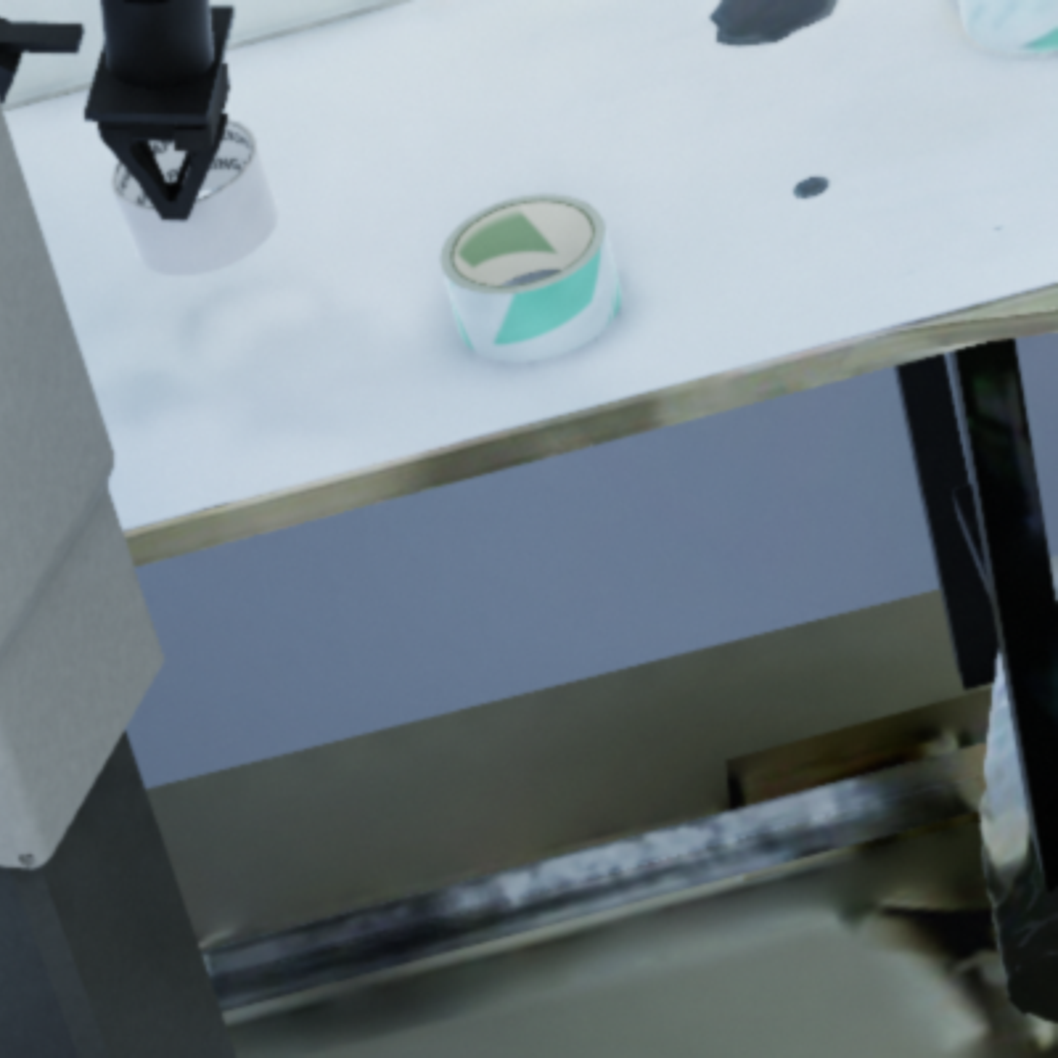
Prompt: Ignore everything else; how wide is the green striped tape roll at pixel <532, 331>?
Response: Approx. 0.09 m.

